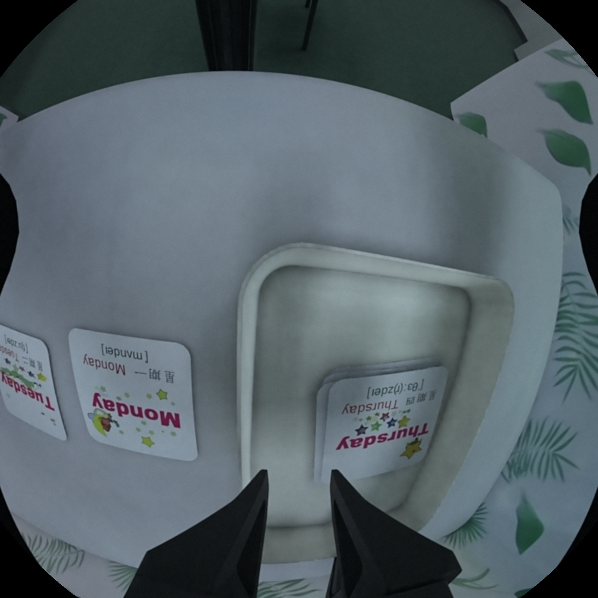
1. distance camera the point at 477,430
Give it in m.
roughly 0.151 m
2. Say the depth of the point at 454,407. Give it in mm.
roughly 179 mm
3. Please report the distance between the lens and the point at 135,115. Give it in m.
roughly 0.116 m
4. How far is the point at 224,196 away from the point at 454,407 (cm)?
roughly 23.7 cm
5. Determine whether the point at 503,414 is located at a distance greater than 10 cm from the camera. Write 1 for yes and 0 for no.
1
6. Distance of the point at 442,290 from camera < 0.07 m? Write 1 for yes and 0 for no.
0
